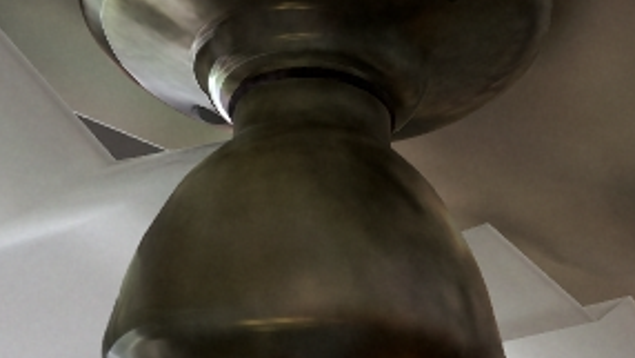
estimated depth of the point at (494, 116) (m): 0.16
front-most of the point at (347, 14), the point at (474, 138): point at (347, 14)
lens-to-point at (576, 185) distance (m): 0.18
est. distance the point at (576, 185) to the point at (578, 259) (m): 0.04
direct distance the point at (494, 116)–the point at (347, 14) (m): 0.05
